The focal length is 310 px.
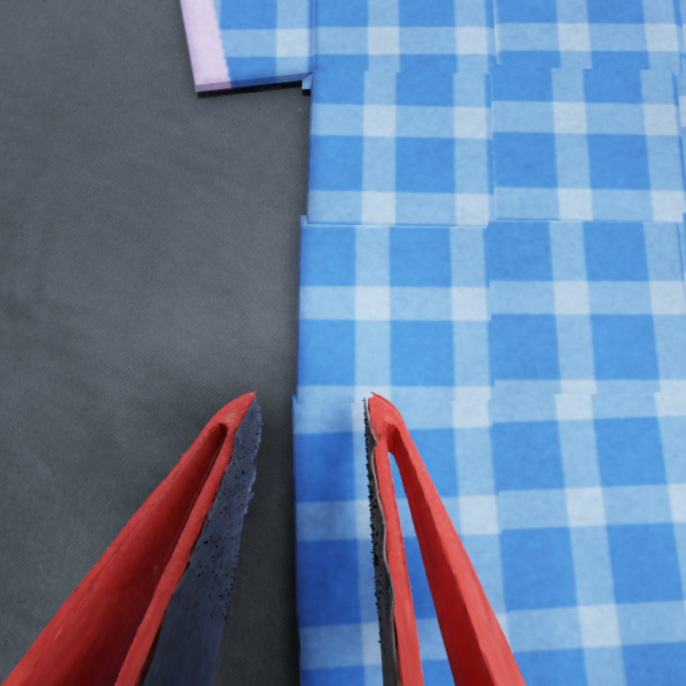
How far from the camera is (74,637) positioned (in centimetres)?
4.0

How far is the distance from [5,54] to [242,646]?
278mm

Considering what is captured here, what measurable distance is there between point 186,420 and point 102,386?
3.8 cm

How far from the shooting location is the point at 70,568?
0.394ft

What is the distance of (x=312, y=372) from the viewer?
0.123 meters

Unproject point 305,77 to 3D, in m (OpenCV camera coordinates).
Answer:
(-0.017, -0.119, 0.138)

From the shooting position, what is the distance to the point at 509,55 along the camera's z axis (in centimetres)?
13.8

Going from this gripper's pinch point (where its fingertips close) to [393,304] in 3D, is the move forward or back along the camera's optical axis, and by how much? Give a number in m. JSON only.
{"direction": "forward", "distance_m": 0.040}

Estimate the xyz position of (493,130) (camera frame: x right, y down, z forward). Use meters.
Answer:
(0.066, -0.093, 0.135)

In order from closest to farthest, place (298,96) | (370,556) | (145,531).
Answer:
(145,531) < (370,556) < (298,96)

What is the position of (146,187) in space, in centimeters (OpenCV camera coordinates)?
(-8.7, -6.9, 13.7)

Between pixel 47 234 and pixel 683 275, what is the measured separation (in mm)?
271

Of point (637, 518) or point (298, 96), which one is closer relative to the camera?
point (637, 518)

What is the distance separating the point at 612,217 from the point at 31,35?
27.6 centimetres

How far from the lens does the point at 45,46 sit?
144 millimetres

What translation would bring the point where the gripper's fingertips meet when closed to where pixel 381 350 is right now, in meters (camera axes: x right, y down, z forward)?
(0.023, -0.016, 0.038)

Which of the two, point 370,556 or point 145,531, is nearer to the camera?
point 145,531

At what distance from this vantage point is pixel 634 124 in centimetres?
13.5

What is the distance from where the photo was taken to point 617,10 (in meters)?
0.141

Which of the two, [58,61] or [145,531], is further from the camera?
[58,61]

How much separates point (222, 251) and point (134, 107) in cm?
8.1

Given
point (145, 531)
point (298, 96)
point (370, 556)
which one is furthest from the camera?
point (298, 96)

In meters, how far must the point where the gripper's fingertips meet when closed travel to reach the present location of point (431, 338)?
0.061

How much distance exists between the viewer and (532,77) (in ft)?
0.450

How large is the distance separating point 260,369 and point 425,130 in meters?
0.125

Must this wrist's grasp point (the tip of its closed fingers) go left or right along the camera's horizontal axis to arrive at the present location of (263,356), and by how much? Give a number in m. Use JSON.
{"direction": "left", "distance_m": 0.026}

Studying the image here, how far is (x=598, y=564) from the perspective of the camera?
0.115 m
